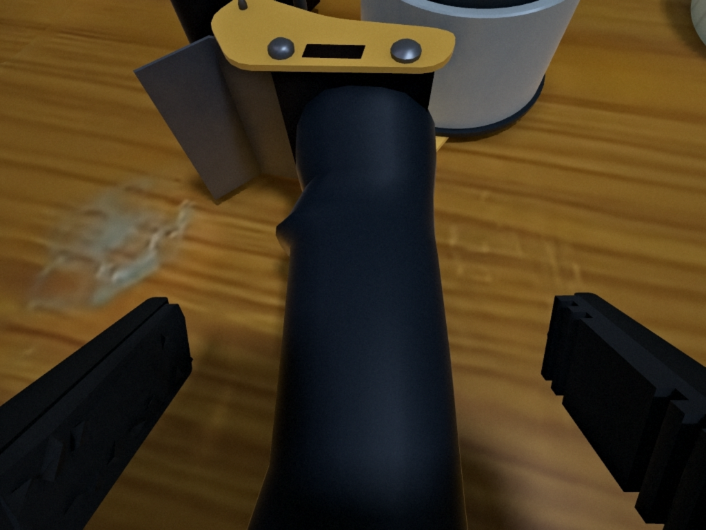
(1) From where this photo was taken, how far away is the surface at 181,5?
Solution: 13 cm
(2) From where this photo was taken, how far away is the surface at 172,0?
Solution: 13 cm
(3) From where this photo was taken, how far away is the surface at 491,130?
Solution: 16 cm
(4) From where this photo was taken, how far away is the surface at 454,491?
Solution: 8 cm
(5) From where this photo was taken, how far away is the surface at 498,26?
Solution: 12 cm
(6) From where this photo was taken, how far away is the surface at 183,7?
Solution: 13 cm
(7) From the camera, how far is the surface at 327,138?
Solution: 10 cm
